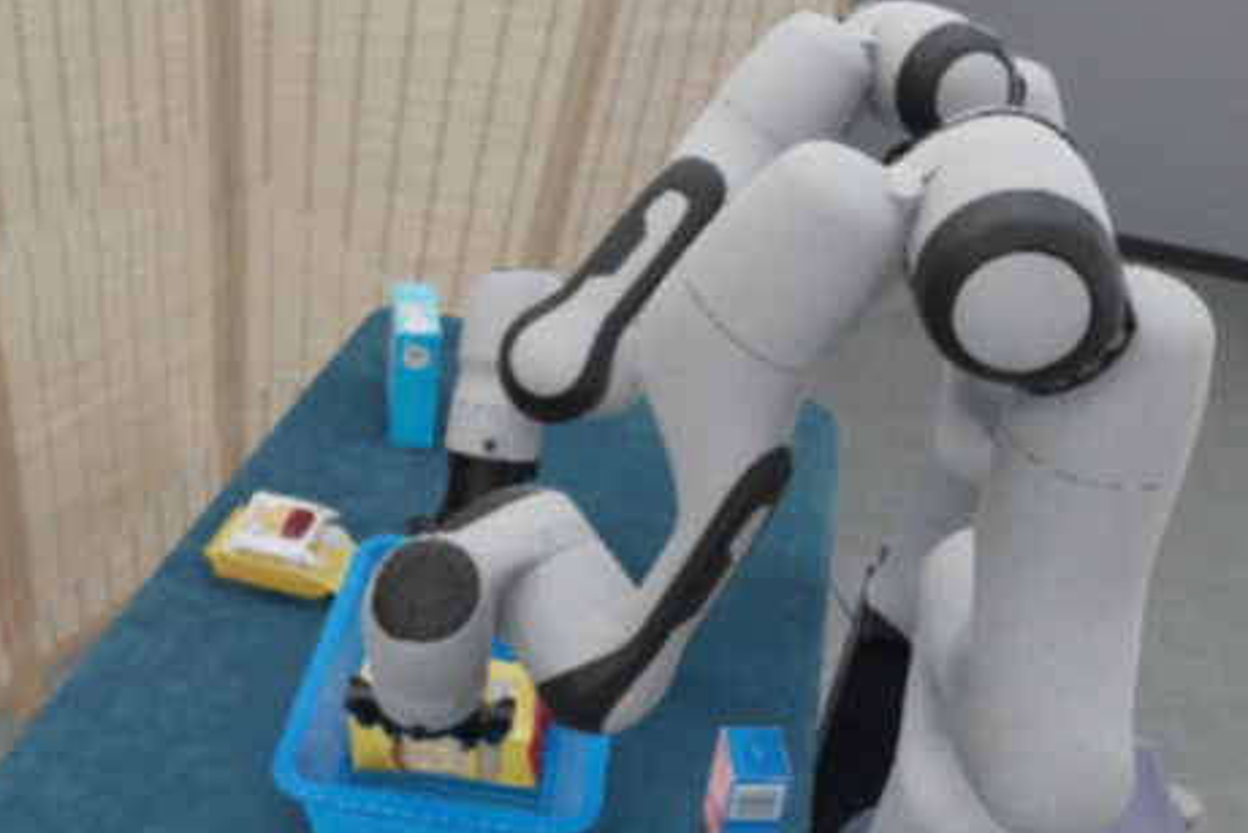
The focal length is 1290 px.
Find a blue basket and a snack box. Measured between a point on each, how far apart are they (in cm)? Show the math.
Blue basket: pixel (571, 809), depth ~ 108.6 cm
Snack box: pixel (405, 392), depth ~ 159.1 cm
Difference in the image plane ~ 42.8 cm
Depth difference = 159.1 - 108.6 = 50.5 cm
Straight-line distance = sqrt(difference in the image plane**2 + depth difference**2) = sqrt(42.8**2 + 50.5**2) = 66.2 cm
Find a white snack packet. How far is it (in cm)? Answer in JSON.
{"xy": [264, 525], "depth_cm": 134.7}
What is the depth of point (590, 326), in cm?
107.2
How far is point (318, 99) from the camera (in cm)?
212.0
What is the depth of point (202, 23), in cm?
200.3
